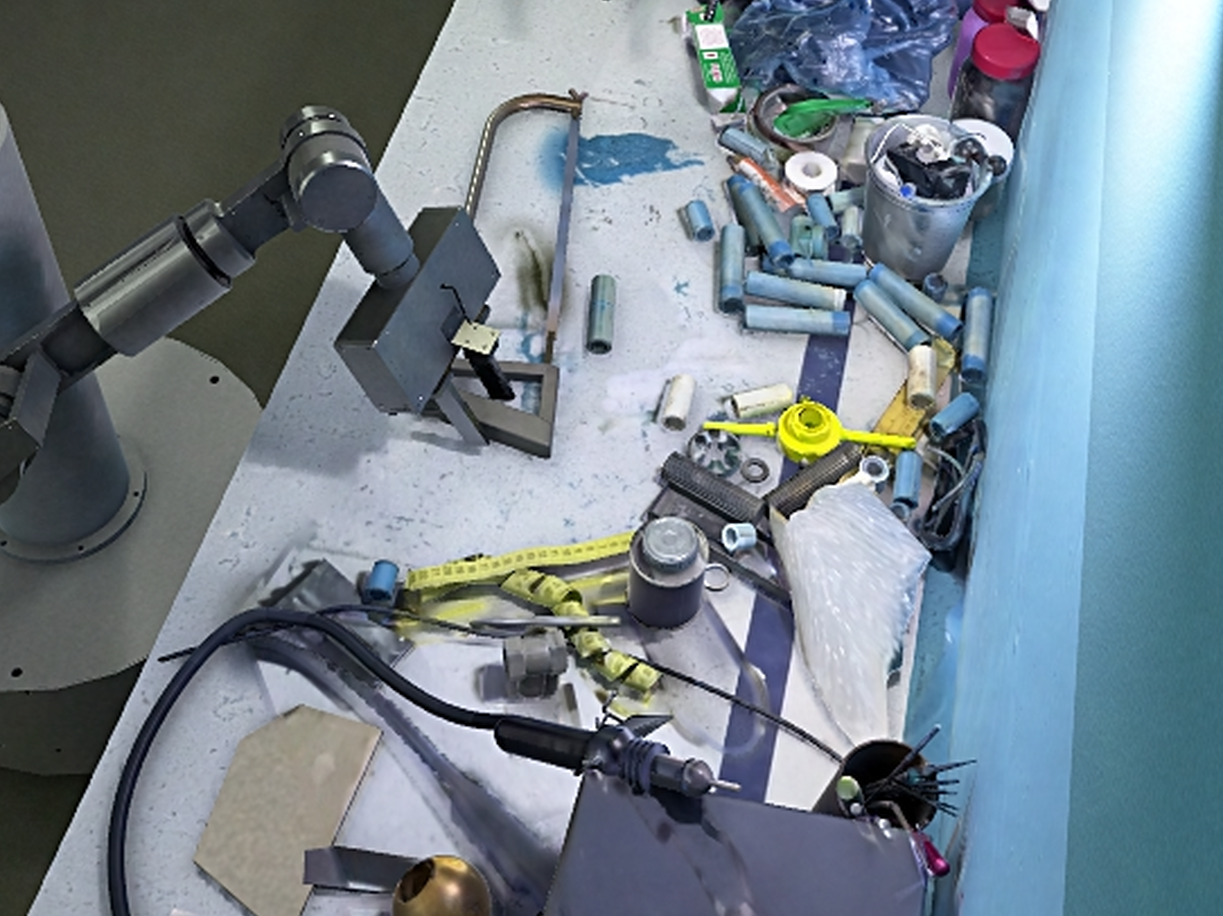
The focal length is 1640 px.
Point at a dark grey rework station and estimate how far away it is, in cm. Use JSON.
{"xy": [779, 876], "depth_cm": 109.2}
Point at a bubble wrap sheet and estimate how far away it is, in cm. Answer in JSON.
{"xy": [838, 533], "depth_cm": 137.5}
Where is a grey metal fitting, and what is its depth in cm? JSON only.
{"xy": [524, 653], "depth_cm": 128.5}
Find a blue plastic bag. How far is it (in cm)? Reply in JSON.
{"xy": [885, 25], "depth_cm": 170.0}
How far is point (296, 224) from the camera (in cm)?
120.1
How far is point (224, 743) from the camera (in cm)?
127.3
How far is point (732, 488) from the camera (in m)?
1.419
